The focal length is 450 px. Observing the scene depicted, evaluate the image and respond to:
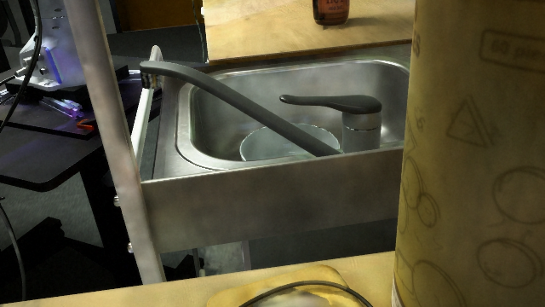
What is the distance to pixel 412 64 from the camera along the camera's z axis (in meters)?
0.247

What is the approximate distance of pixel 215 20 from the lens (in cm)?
127.9

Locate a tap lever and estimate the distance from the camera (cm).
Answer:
(363, 102), 49.0 cm

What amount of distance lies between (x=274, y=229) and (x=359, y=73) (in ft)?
1.743

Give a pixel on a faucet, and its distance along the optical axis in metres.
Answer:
(275, 121), 0.530 metres

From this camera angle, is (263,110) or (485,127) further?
(263,110)

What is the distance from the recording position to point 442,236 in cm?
24.2

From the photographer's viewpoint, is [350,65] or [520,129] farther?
[350,65]

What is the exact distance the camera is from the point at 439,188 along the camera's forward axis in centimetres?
23.3

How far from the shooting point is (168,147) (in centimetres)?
64.8

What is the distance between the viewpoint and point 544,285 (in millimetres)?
209

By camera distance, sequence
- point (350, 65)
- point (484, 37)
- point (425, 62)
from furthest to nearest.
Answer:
point (350, 65) > point (425, 62) > point (484, 37)

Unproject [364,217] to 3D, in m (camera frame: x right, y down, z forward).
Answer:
(0.104, 0.073, 0.515)

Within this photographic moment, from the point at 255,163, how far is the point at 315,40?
54.9cm

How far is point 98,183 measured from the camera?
1106 mm

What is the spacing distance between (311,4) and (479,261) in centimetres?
126.8

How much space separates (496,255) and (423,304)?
75mm

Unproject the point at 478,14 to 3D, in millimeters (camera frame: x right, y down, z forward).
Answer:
(83, -56, 183)

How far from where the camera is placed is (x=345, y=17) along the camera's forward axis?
114.9 centimetres
